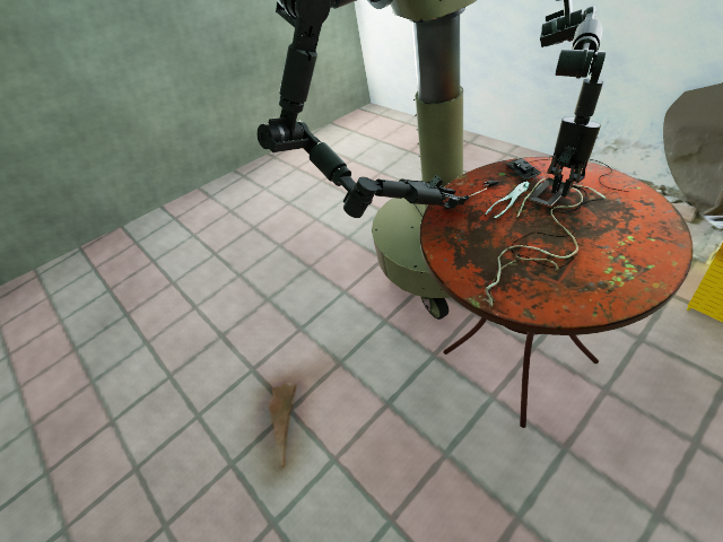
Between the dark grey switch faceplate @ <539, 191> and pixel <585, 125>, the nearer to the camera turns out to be pixel <585, 125>.
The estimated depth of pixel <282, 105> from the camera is 107.2 centimetres.
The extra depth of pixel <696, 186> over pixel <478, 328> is 47.1 centimetres.
